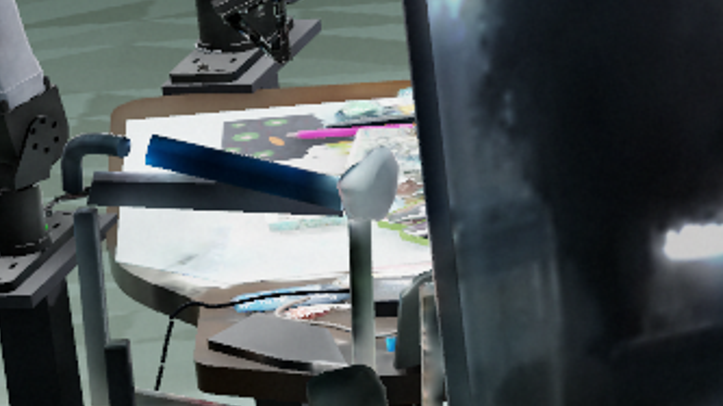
Prompt: I want to know how far the point at [509, 281] is from the camera.
[1] 3.8 m
[2] 7.0 m
[3] 23.1 m
[4] 12.7 m
Response: [1] 3.8 m

Prompt: Distance of the point at [552, 346] from the lens?
[1] 1.1 m
[2] 2.0 m
[3] 3.8 m
[4] 0.6 m
Response: [3] 3.8 m

Prompt: Give me the depth of the point at [561, 324].
[1] 2.4 m
[2] 3.8 m
[3] 6.1 m
Response: [2] 3.8 m

Prompt: For this image, is the point at [563, 350] less than 2 m away from the camera?
[1] No
[2] Yes
Response: [1] No

Prompt: How far back from the lens is the point at [559, 74]?
[1] 5.8 m
[2] 3.8 m
[3] 2.5 m
Response: [2] 3.8 m

Prompt: Range to the point at [513, 333]?
[1] 3.8 m
[2] 7.0 m
Response: [1] 3.8 m

Prompt: What is the distance between the point at [209, 233] and the point at [509, 281], measured point to point?
[1] 0.5 m
[2] 0.8 m
[3] 0.3 m
[4] 1.2 m
Response: [2] 0.8 m

